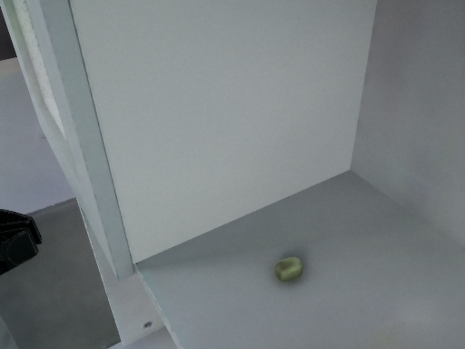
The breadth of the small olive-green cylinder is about 0.02 m.
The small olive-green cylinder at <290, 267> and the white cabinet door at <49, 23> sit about 0.24 m from each other.
